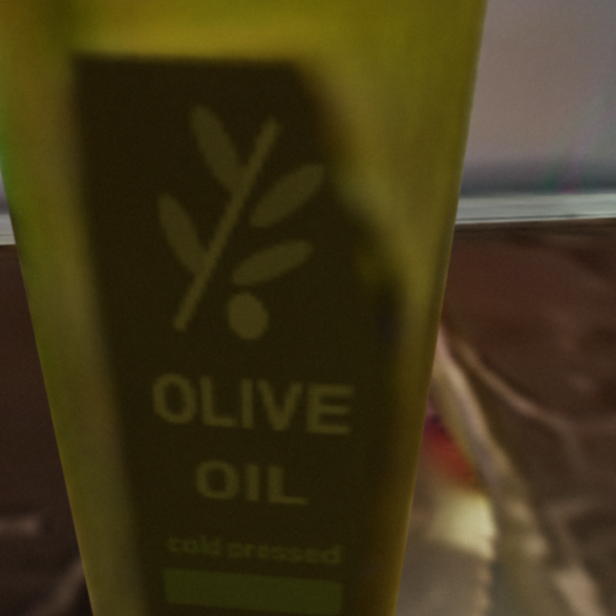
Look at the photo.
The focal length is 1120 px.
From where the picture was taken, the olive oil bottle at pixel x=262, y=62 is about 8.5 cm away.
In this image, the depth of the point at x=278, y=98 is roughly 8.8 cm.
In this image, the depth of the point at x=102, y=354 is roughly 10.9 cm.
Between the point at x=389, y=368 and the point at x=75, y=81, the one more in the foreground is the point at x=75, y=81.
